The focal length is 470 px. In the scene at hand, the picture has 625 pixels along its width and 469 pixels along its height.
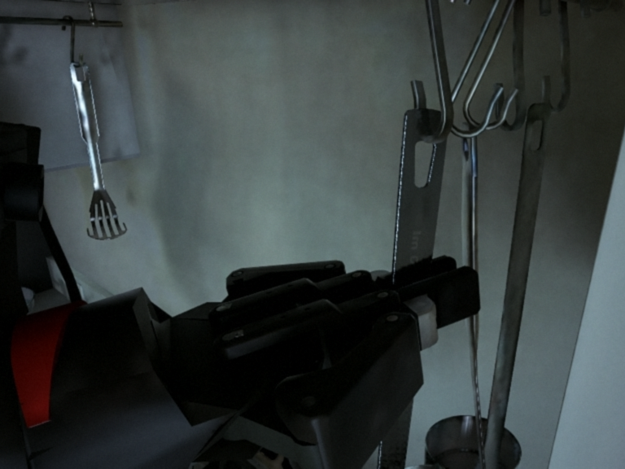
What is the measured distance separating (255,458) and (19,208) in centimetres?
75.0

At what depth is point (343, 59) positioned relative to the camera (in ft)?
1.786

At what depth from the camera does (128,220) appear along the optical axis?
41.92 inches

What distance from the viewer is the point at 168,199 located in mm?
918

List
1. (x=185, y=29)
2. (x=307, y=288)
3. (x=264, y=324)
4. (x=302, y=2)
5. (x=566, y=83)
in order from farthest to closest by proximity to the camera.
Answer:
(x=185, y=29) → (x=302, y=2) → (x=566, y=83) → (x=307, y=288) → (x=264, y=324)

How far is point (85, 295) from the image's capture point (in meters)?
1.338

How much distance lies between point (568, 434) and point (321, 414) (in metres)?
0.070

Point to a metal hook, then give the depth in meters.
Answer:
(436, 36), 0.169 meters

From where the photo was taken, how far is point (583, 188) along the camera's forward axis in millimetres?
401

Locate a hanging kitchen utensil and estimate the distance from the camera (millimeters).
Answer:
[413,225], 191 millimeters

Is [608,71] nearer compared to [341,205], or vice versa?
[608,71]

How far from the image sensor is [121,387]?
13.9 cm

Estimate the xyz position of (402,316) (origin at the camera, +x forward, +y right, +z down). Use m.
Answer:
(0.162, 0.032, 0.029)

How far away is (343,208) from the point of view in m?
0.611

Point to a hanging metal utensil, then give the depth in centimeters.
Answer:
(89,138), 80.2 centimeters

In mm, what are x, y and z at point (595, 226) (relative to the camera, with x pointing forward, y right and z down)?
(403, 256, -7)

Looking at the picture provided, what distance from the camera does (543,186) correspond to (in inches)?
16.75

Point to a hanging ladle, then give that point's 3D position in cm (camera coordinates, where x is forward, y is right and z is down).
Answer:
(530, 185), at (25.3, 12.2, -2.8)

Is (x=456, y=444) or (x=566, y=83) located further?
(x=456, y=444)

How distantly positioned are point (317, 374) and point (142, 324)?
0.059 metres

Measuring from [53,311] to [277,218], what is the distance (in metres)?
0.554
